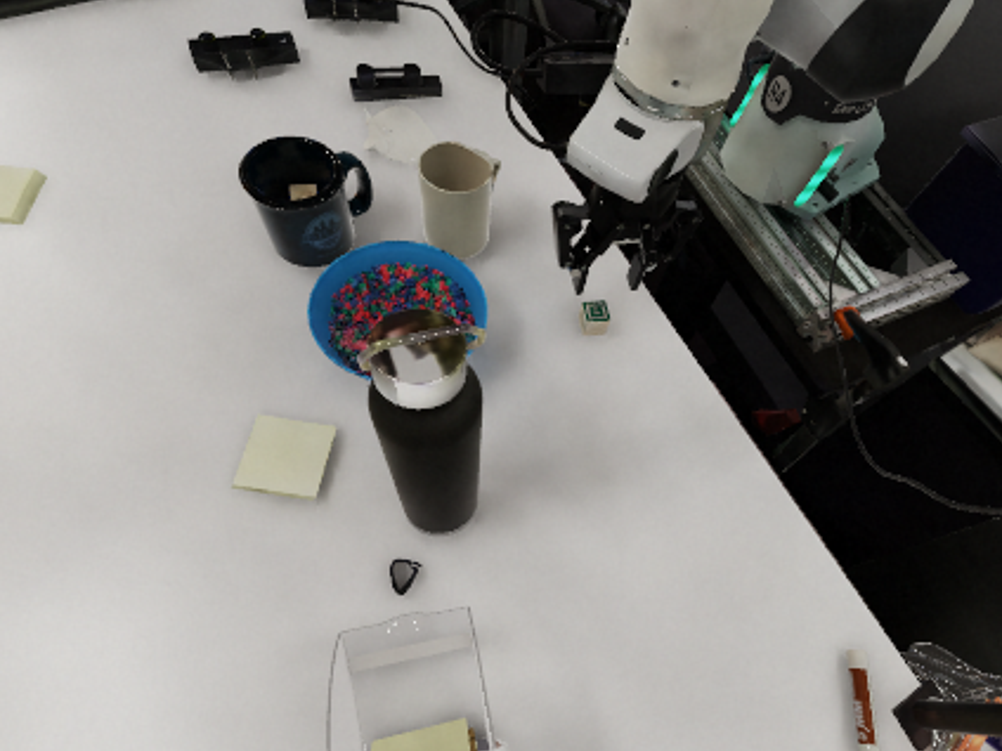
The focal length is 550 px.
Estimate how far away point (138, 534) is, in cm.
49.5
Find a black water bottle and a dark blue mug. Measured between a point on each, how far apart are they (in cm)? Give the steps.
Black water bottle: pixel (445, 473), depth ≈ 38.1 cm
Dark blue mug: pixel (306, 237), depth ≈ 59.2 cm
Difference across the image ≈ 31.4 cm
Depth difference = 59.2 - 38.1 = 21.1 cm
Straight-line distance = sqrt(difference across the image^2 + depth difference^2) = sqrt(31.4^2 + 21.1^2) = 37.8 cm
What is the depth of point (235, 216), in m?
0.65
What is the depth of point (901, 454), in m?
0.93
